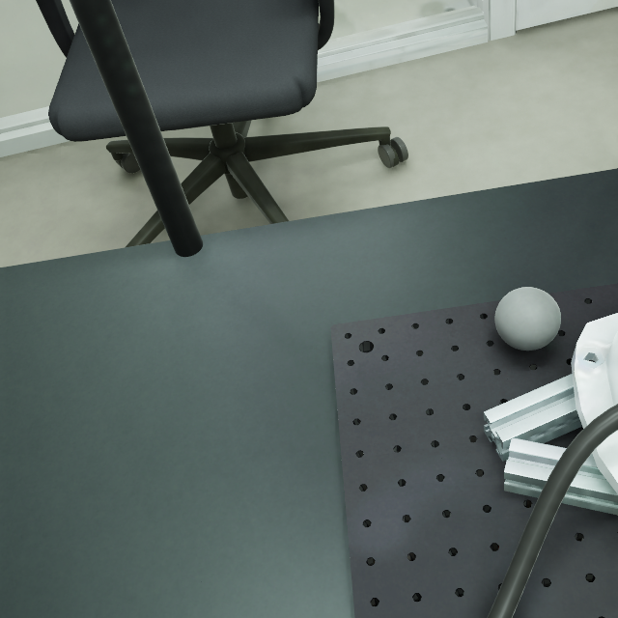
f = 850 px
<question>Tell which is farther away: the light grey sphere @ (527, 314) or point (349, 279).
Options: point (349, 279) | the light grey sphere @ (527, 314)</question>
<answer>point (349, 279)</answer>
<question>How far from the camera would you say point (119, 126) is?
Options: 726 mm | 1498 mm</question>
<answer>1498 mm</answer>
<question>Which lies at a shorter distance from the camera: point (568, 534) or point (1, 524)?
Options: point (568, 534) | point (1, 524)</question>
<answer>point (568, 534)</answer>
